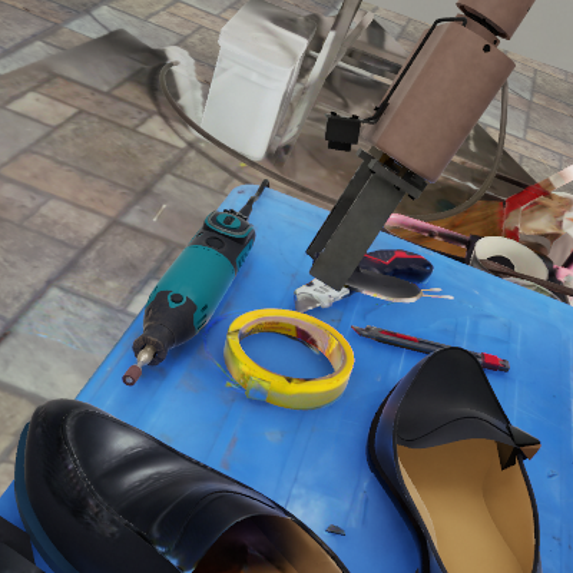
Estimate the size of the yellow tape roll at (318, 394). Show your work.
True size ≈ 9.8 cm
Edges: (224, 341), (349, 375)
Apparent size = √((349 - 224)² + (375 - 341)²) = 130 px
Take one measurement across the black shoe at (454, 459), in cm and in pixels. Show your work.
True size ≈ 11.8 cm
Edges: (366, 461), (531, 459)
Apparent size = √((531 - 366)² + (461 - 459)²) = 165 px
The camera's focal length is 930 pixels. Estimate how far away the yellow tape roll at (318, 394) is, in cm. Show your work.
Distance from the camera = focal length · true size / apparent size = 930 · 9.8 / 130 = 70.1 cm
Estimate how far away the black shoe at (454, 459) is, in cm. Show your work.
Distance from the camera = focal length · true size / apparent size = 930 · 11.8 / 165 = 66.5 cm
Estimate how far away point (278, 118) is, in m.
2.191
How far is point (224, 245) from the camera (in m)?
0.762
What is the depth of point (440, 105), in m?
0.605
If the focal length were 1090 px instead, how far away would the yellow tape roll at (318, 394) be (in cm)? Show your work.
Distance from the camera = focal length · true size / apparent size = 1090 · 9.8 / 130 = 82.2 cm
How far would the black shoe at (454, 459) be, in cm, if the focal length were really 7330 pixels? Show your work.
Distance from the camera = focal length · true size / apparent size = 7330 · 11.8 / 165 = 524.2 cm
